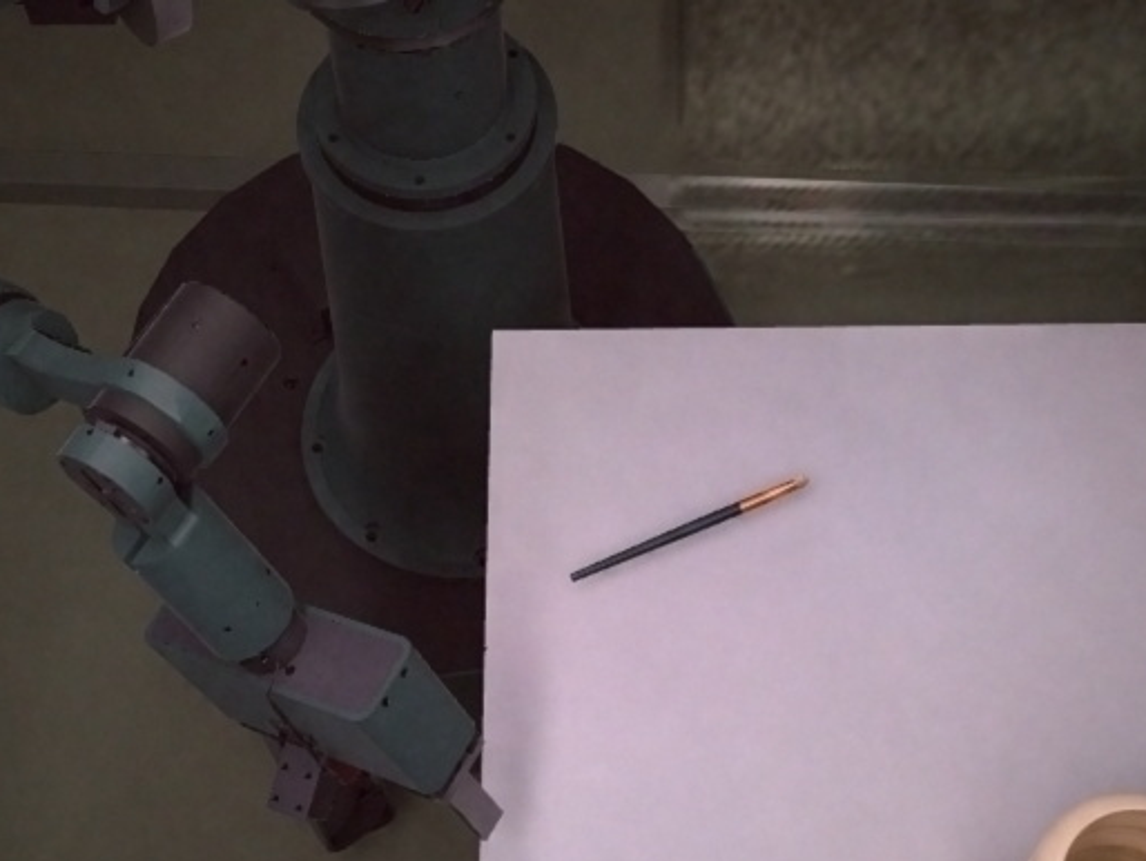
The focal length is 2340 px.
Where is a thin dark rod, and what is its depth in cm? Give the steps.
Position in the image: (589, 569)
Edges: (571, 578), (809, 478)
Size in the image = sqrt((809 - 571)^2 + (578 - 478)^2) = 258 px
True size: about 14.7 cm
Distance from the camera = focal length * true size / size in the image = 2340 * 14.7 / 258 = 133.3 cm
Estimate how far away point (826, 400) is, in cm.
135.5
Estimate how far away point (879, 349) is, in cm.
136.9
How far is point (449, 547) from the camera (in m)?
1.721
